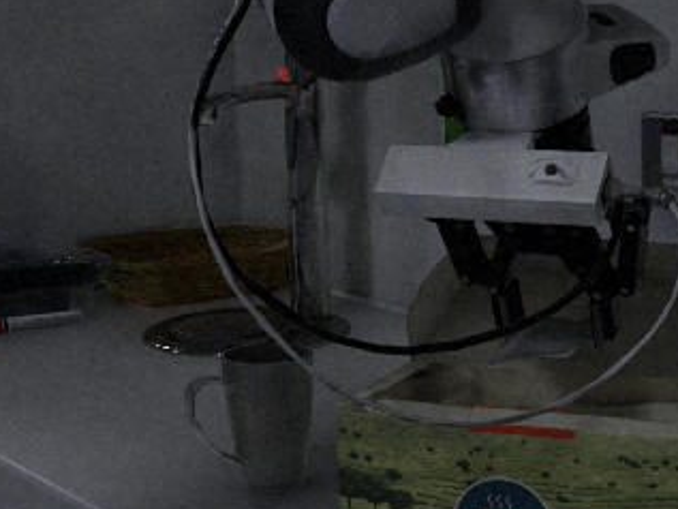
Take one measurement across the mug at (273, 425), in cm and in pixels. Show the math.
Physical size ≈ 9.3 cm
Edge pixels: (222, 374), (307, 459)
Size in pixels = √((307 - 222)² + (459 - 374)²) = 120 px
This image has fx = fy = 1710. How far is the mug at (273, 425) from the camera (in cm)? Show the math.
Depth = focal length × physical size / size in pixels = 1710 × 9.3 / 120 = 132.5 cm
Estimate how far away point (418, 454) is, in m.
1.062
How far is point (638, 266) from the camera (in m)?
1.048
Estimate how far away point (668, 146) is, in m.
1.530
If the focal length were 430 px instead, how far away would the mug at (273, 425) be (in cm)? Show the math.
Depth = focal length × physical size / size in pixels = 430 × 9.3 / 120 = 33.3 cm
